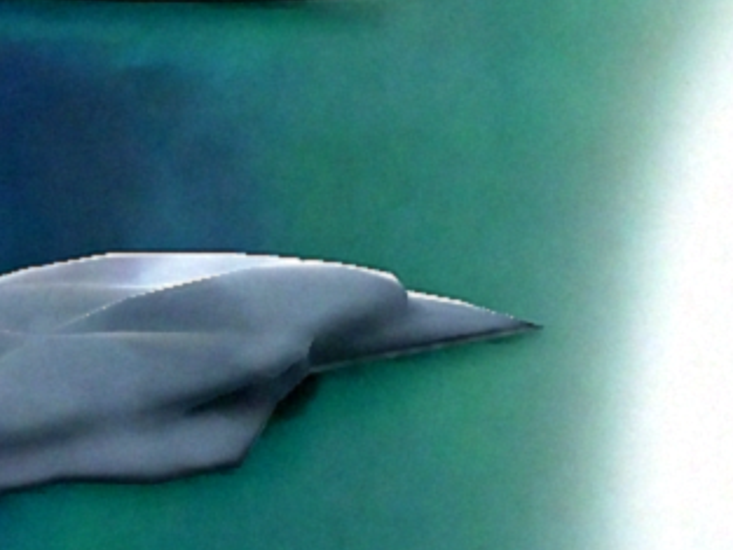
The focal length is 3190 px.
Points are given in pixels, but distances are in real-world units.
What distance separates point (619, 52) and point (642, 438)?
15.0 cm

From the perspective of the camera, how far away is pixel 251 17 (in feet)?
2.27

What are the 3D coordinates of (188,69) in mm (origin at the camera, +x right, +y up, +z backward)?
(-37, 43, -671)

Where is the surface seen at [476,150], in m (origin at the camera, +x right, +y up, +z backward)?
(0.022, 0.025, -0.631)

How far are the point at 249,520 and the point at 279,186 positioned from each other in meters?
0.12

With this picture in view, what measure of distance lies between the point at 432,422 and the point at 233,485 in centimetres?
3.7

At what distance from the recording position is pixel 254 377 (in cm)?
54.1

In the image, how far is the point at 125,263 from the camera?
1.907ft

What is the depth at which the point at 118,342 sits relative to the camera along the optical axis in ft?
1.79

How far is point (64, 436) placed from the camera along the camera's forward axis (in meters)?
0.54

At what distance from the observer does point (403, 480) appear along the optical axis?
529 mm

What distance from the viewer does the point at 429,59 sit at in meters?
0.67

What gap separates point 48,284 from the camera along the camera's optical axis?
57.1 cm

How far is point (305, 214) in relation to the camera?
61.2 cm

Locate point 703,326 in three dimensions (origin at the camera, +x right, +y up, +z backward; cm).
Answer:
(6.0, -0.9, -56.7)

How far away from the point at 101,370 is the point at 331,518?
0.162 feet

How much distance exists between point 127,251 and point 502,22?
0.12 metres
